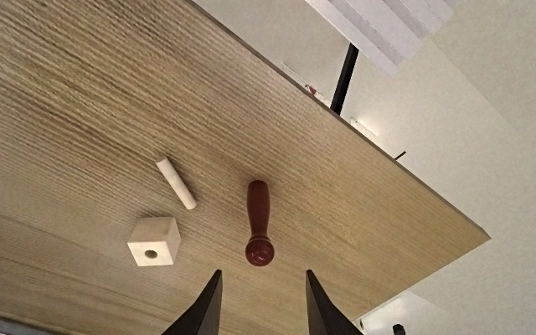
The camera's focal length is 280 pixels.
tool-frame planar end effector move to the wooden dowel at <182, 188>: 2.5 inches left and 1.2 inches up
closer to fingertips, the dark red wooden peg at <255, 251> vs the light wooden block at <162, 239>: the dark red wooden peg
tool tip to the point at <280, 179> along axis: 3.2 inches
